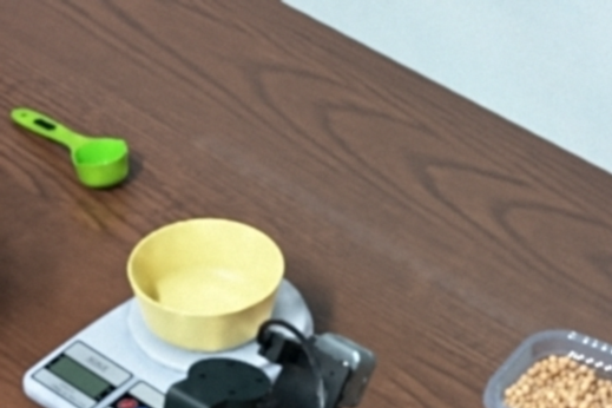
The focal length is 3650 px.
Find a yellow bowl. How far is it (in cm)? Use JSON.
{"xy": [215, 302], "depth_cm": 287.5}
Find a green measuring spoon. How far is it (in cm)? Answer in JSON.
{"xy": [98, 153], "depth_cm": 307.1}
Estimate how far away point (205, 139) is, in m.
3.111
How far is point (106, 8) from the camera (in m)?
3.262
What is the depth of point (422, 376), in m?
2.871
